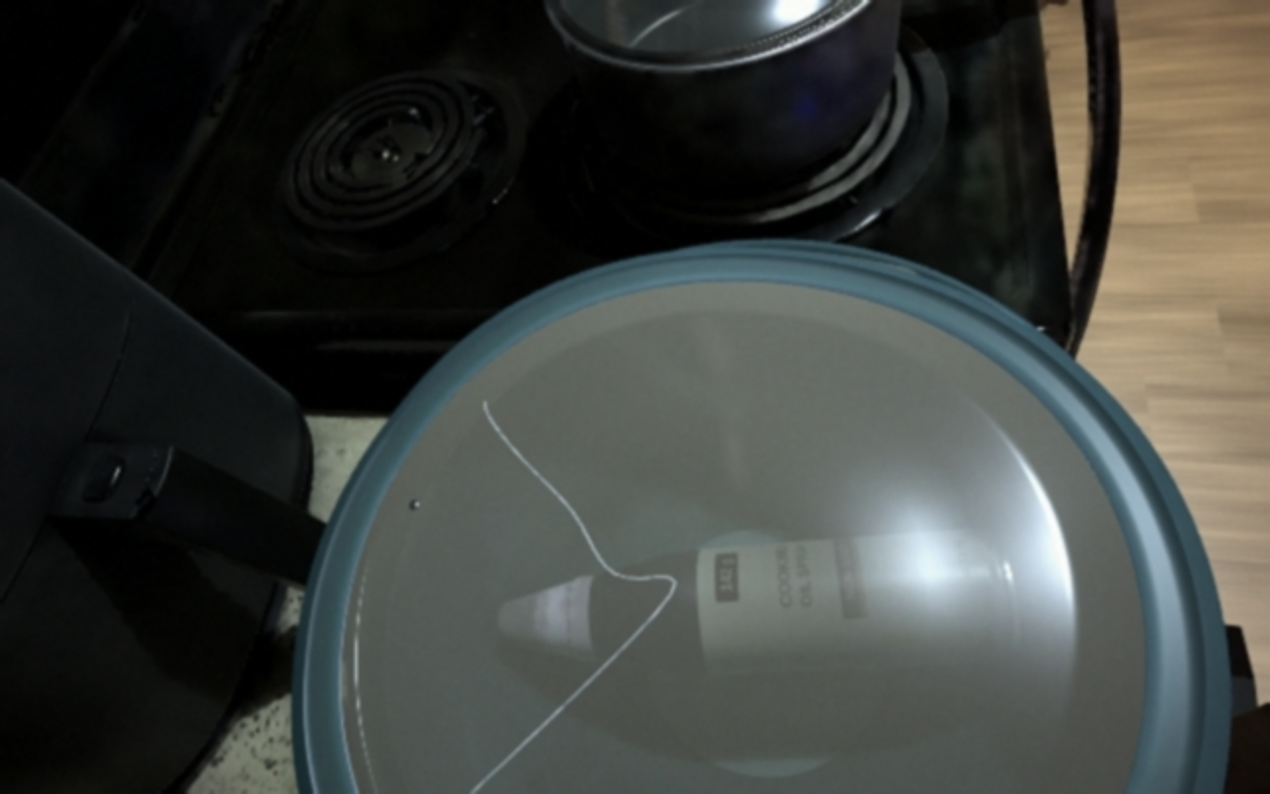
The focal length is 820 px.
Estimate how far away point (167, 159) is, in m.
0.576
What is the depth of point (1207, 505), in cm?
118.9
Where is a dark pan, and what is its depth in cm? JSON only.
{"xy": [824, 110], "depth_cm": 42.5}
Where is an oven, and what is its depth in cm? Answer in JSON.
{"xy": [1102, 108], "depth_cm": 52.9}
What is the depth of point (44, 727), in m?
0.345
